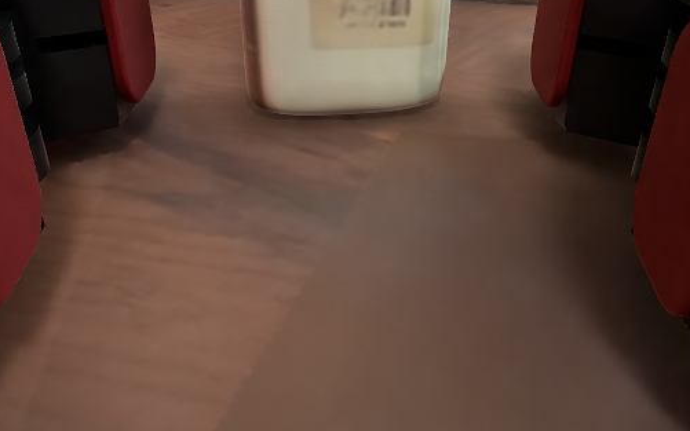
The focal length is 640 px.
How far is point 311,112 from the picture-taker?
15.6 cm

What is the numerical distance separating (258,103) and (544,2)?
0.071 m

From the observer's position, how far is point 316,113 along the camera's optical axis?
0.515 ft

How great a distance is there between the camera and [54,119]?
0.129 m

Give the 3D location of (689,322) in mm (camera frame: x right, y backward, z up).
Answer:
(43, -79, -13)

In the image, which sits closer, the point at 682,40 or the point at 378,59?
the point at 682,40

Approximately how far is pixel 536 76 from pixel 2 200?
11.7 centimetres

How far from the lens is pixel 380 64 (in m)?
0.151

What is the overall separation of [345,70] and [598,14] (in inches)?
2.21

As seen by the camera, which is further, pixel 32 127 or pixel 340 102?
pixel 340 102

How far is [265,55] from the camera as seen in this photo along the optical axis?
149 mm

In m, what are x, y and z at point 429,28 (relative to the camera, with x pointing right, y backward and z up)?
(0.020, -0.150, 0.044)

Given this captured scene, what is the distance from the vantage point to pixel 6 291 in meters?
0.082

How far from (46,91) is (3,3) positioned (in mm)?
17

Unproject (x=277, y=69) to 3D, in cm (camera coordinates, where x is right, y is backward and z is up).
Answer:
(-1.6, -15.0, 3.4)

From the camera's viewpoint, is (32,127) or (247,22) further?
(247,22)

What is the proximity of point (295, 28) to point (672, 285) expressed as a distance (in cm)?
9.8

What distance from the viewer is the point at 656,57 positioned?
0.392 feet

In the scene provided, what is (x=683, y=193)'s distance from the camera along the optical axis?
7.7 cm

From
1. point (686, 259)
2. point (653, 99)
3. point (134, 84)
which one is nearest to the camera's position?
point (686, 259)

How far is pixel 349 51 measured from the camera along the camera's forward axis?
14.8cm

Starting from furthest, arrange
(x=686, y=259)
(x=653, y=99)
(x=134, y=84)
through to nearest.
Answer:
(x=134, y=84)
(x=653, y=99)
(x=686, y=259)

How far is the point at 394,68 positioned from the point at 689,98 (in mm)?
83
